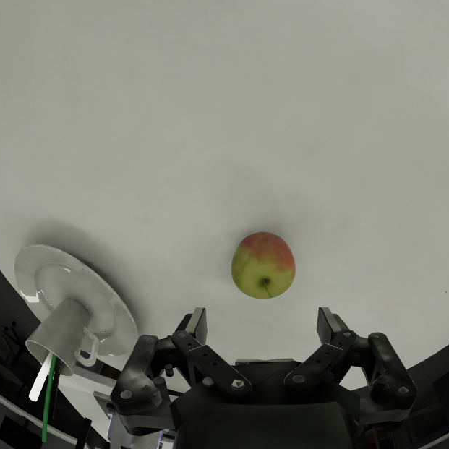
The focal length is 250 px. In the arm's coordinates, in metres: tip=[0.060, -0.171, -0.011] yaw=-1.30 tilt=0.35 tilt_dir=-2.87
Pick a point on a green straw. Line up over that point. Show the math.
Green straw: at (50, 380)
Where the gripper would land: (261, 273)
Offset right in the picture: about -0.329 m
Offset up in the picture: about -0.173 m
Picture right, in the arm's axes = (cos(yaw), sin(yaw)) = (cos(-1.30), sin(-1.30)) = (0.267, -0.964)
Picture up, in the arm's axes = (-sin(yaw), cos(yaw)) = (0.964, 0.267)
Move = offset right * picture right + offset up * picture up = -0.329 * (0.267, -0.964) + (-0.173) * (0.964, 0.267) = (-0.255, 0.271) m
New position = tip + move = (0.060, -0.171) + (-0.255, 0.271) = (-0.195, 0.100) m
Length of the move = sqrt((-0.255)^2 + 0.271^2) = 0.372 m
Lined up before moving (within 0.02 m)? 0.372 >= 0.02, so no
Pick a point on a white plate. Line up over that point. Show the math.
White plate: at (116, 331)
Where the gripper would land: (261, 273)
Offset right in the picture: about -0.245 m
Offset up in the picture: about -0.173 m
Picture right, in the arm's axes = (cos(yaw), sin(yaw)) = (cos(-1.30), sin(-1.30)) = (0.267, -0.964)
Picture up, in the arm's axes = (-sin(yaw), cos(yaw)) = (0.964, 0.267)
Move = offset right * picture right + offset up * picture up = -0.245 * (0.267, -0.964) + (-0.173) * (0.964, 0.267) = (-0.232, 0.190) m
New position = tip + move = (0.060, -0.171) + (-0.232, 0.190) = (-0.172, 0.019) m
Length of the move = sqrt((-0.232)^2 + 0.190^2) = 0.300 m
Lined up before moving (within 0.02 m)? 0.300 >= 0.02, so no
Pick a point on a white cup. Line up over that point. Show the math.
White cup: at (61, 330)
Where the gripper would land: (261, 273)
Offset right in the picture: about -0.288 m
Offset up in the picture: about -0.103 m
Picture right, in the arm's axes = (cos(yaw), sin(yaw)) = (cos(-1.30), sin(-1.30)) = (0.267, -0.964)
Picture up, in the arm's axes = (-sin(yaw), cos(yaw)) = (0.964, 0.267)
Move = offset right * picture right + offset up * picture up = -0.288 * (0.267, -0.964) + (-0.103) * (0.964, 0.267) = (-0.176, 0.250) m
New position = tip + move = (0.060, -0.171) + (-0.176, 0.250) = (-0.116, 0.079) m
Length of the move = sqrt((-0.176)^2 + 0.250^2) = 0.306 m
Lined up before moving (within 0.02 m)? 0.306 >= 0.02, so no
